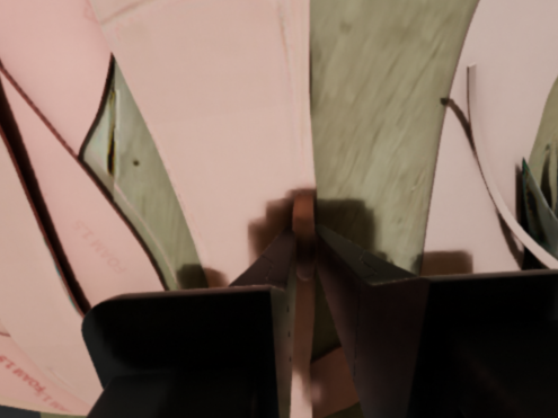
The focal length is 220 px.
**Question:** how far the thin pink foam trimming from gripper fingers
**Answer:** 0.143 metres.

**Question:** how far the red handled scissors at pixel [556, 228] from gripper fingers
**Answer:** 0.158 metres.

